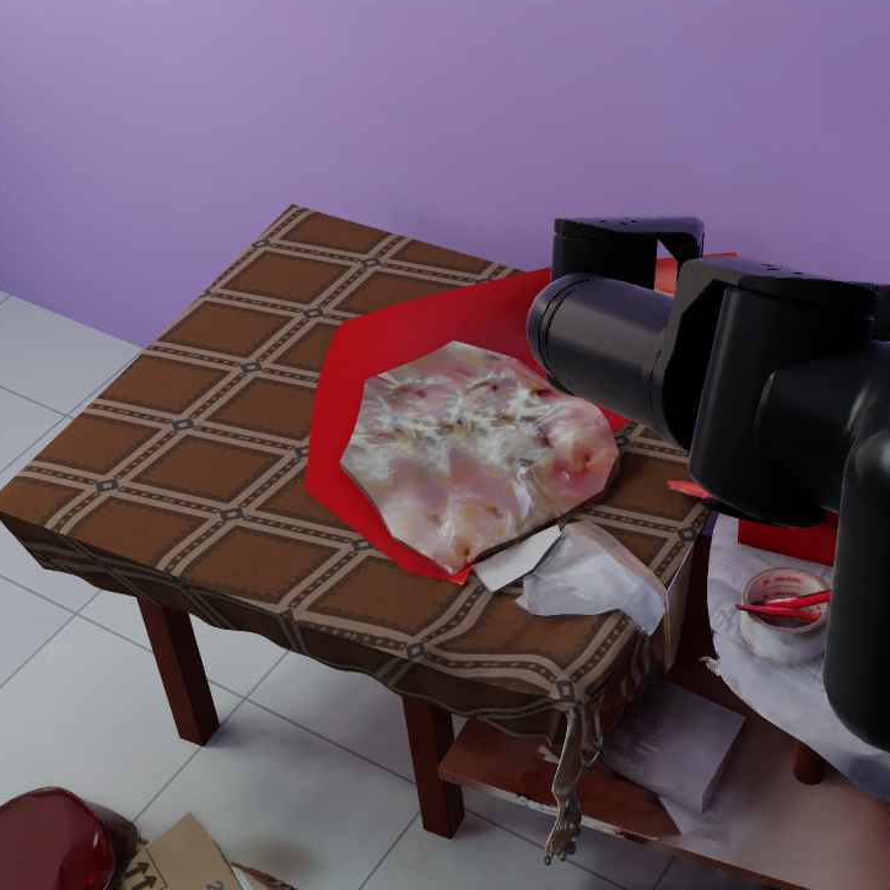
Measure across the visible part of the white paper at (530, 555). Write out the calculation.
Actual size ≈ 8.8 cm
Opposite edges: (481, 580), (558, 542)
Apparent size = √((558 − 481)² + (580 − 542)²) = 86 px
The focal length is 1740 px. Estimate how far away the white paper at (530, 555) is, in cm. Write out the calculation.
Depth = focal length × actual size / apparent size = 1740 × 8.8 / 86 = 178.0 cm
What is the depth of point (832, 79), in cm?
180.3
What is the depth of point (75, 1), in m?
2.405
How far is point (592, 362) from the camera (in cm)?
112.1
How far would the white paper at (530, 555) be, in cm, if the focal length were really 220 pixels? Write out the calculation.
Depth = focal length × actual size / apparent size = 220 × 8.8 / 86 = 22.5 cm
